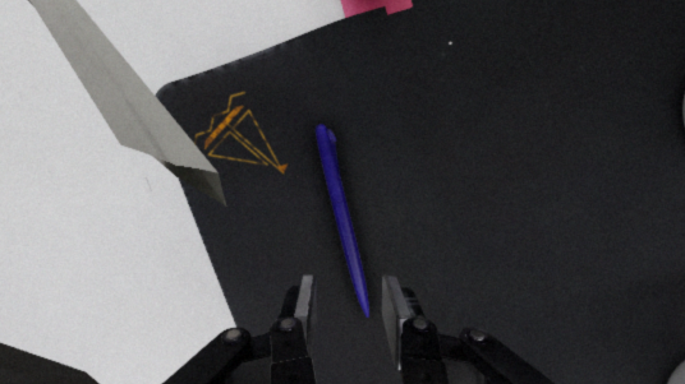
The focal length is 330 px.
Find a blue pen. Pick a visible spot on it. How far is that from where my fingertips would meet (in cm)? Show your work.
Where the fingertips would meet: at (349, 292), depth ≈ 16.5 cm
Blue pen: at (326, 139), depth ≈ 21.6 cm
Forward = object depth − fingertip depth = 21.6 − 16.5 = 5.1 cm
Right of the fingertips ≈ -1.3 cm
Down from the fingertips ≈ -7.8 cm
Straight-line distance = √(forward² + right² + down²) = √(5.1² + (-1.3)² + (-7.8)²) = 9.4 cm
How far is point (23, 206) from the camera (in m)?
0.231
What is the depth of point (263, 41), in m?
0.219
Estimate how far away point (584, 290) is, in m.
0.240
